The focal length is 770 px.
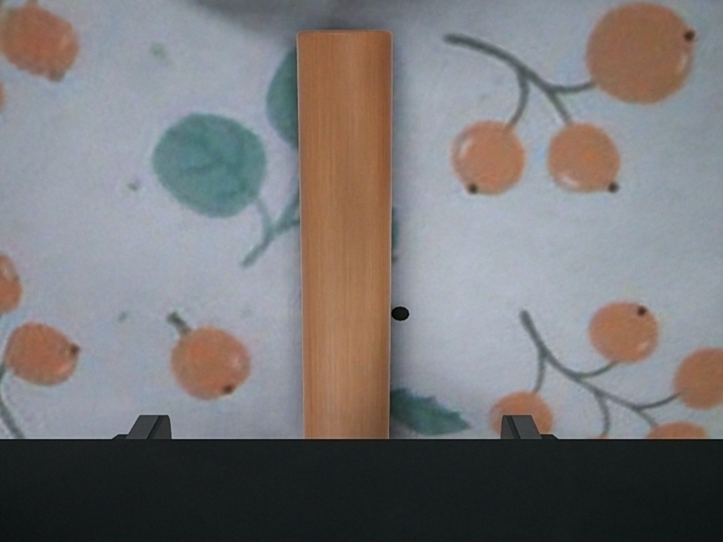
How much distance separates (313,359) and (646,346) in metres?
0.106

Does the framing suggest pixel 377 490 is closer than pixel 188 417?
Yes

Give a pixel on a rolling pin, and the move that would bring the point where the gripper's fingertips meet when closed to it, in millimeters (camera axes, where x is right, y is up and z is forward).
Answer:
[339,128], offset (1, 81, -9)

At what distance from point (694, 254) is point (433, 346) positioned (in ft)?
0.276

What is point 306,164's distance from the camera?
8.07 inches

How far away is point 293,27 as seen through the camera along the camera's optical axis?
214mm

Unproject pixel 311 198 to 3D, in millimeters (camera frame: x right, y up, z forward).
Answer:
(-14, 19, 206)

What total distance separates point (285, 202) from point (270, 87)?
0.034m

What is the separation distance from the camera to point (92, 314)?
0.786ft

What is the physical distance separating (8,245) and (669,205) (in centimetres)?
20.0

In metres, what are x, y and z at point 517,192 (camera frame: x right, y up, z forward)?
(0.046, 0.023, 0.228)

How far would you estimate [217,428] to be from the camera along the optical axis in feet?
0.821

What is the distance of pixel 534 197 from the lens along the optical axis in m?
0.228

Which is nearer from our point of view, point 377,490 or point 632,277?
point 377,490

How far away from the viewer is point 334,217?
0.203 meters

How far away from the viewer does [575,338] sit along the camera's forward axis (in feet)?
0.791

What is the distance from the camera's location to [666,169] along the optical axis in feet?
0.740

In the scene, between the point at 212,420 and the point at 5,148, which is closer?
the point at 5,148
